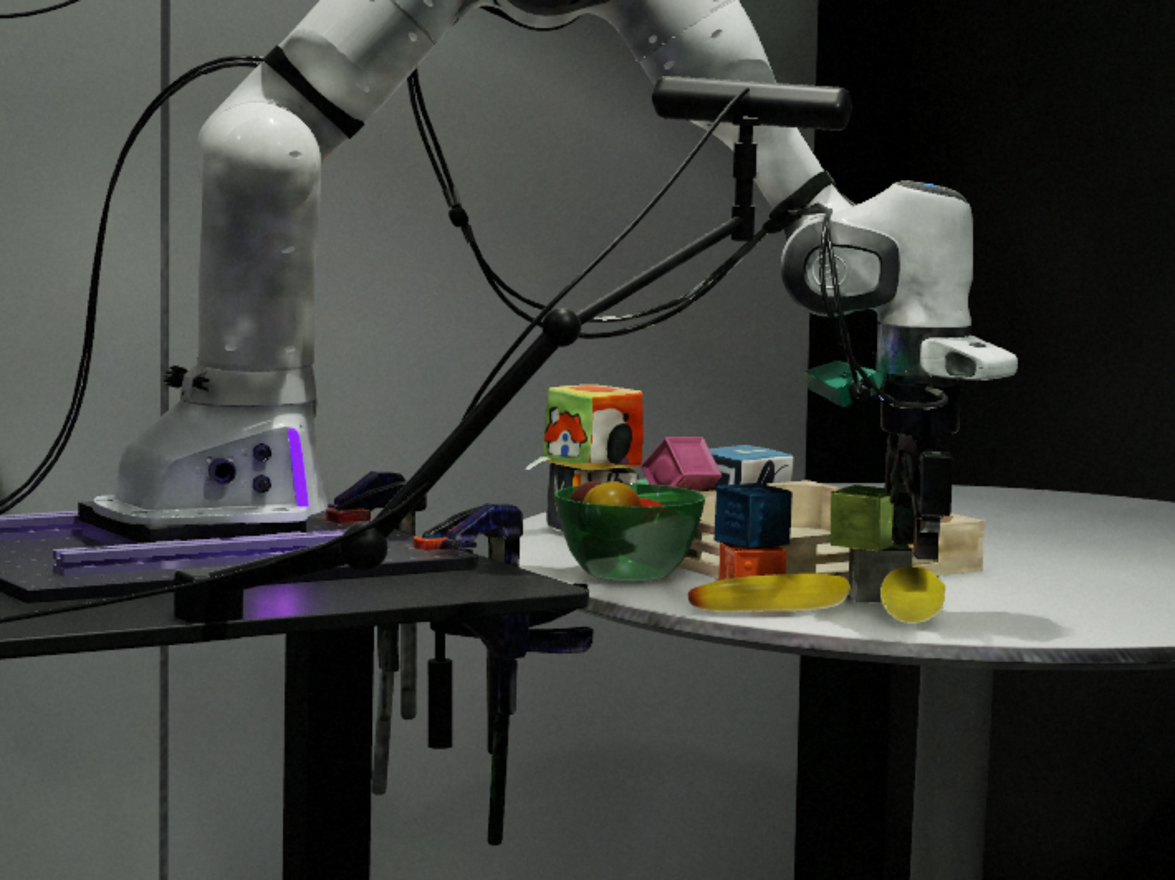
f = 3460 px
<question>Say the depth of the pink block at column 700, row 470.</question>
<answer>Approx. 12.3 ft.</answer>
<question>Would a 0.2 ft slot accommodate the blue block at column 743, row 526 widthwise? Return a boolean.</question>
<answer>False</answer>
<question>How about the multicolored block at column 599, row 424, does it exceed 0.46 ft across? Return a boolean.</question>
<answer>False</answer>
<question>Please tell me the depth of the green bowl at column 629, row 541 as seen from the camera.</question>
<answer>Approx. 11.4 ft.</answer>
